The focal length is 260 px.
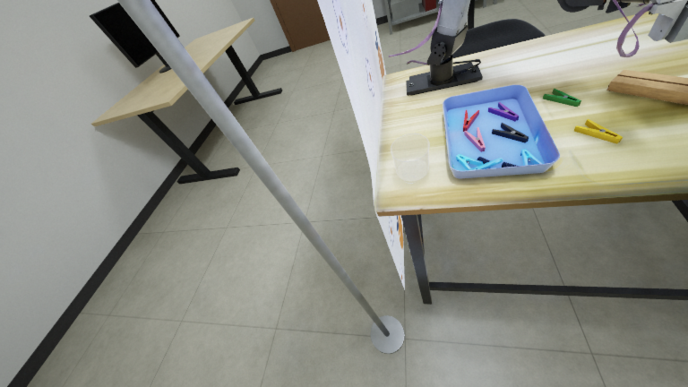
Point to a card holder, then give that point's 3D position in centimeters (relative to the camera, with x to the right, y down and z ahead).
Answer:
[646, 89], at (60.7, -21.0, 51.8)

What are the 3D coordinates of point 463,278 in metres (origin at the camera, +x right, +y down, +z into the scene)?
(0.515, 0.365, 1.112)

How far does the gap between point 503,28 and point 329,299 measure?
169.4 centimetres

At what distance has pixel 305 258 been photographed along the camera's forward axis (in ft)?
4.671

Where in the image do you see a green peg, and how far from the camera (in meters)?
(571, 101), 0.568 meters

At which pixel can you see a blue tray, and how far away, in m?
(460, 105), 0.677 m

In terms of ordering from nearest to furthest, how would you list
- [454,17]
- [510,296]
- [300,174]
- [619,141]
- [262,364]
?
[619,141] < [454,17] < [510,296] < [262,364] < [300,174]

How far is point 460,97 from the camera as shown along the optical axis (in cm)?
66.3

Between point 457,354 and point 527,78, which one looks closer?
point 527,78

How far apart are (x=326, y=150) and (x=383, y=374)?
4.844ft

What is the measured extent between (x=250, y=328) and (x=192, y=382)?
32.4 centimetres

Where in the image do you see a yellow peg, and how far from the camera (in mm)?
[597, 133], 498 mm

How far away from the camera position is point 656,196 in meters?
0.409

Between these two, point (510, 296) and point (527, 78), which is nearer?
point (527, 78)

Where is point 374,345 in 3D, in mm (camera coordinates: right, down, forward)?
(121, 614, 1043)

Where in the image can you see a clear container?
(410, 156)

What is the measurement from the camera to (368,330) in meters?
1.096

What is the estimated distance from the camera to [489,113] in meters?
0.634

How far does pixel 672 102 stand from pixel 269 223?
65.97 inches

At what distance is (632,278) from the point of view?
0.938 meters

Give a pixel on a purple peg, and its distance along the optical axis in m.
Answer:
(504, 113), 0.602 m

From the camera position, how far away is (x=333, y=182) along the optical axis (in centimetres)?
174.7

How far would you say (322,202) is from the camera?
1.660m
